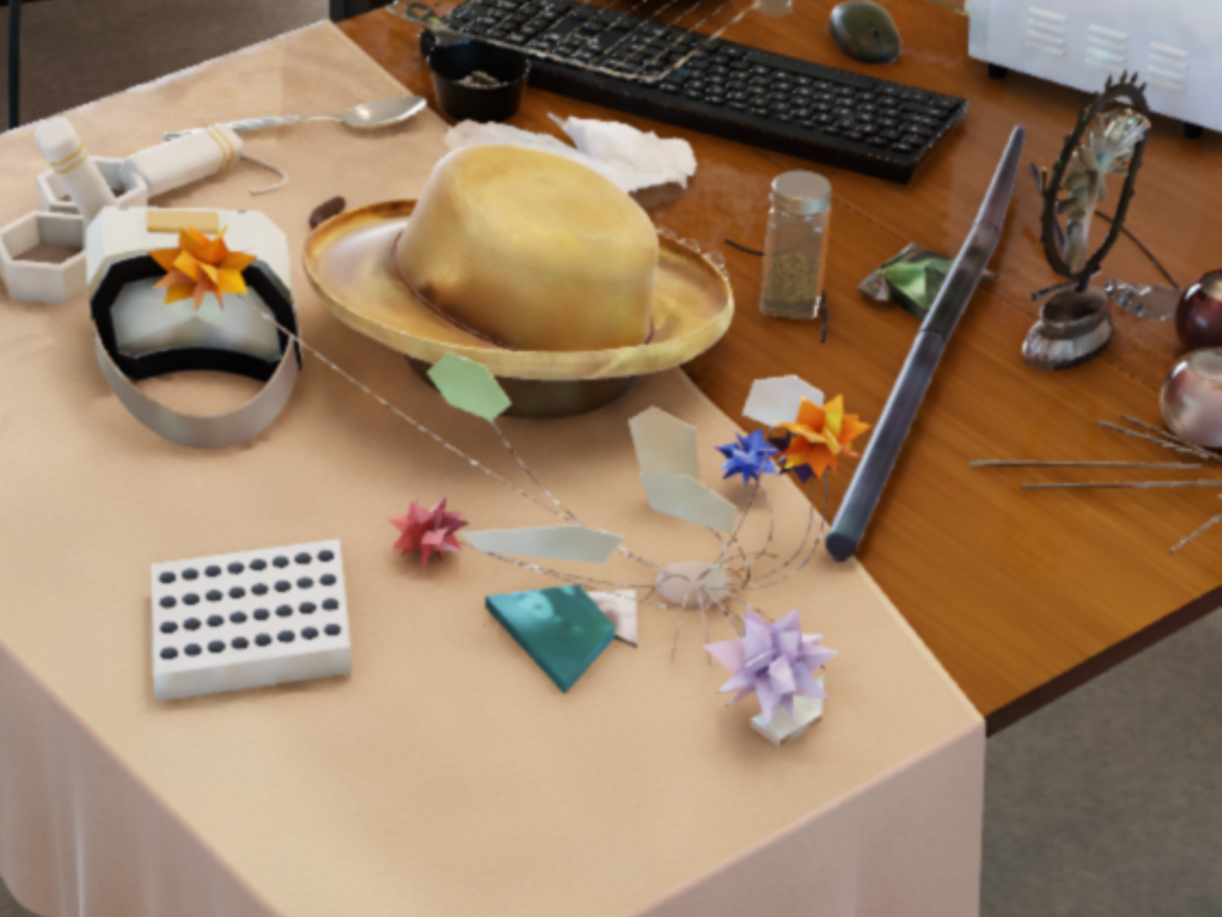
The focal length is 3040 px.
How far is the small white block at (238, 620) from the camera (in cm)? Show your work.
Real size ≈ 12.4 cm
Endpoints: (151, 633), (346, 606)
Size in the image = √((346 - 151)² + (633 - 606)²) = 197 px
Distance from the camera = focal length · real size / size in the image = 3040 · 12.4 / 197 = 191.4 cm
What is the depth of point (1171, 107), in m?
2.461
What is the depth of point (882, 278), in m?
2.269
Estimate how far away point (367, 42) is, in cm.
260.2
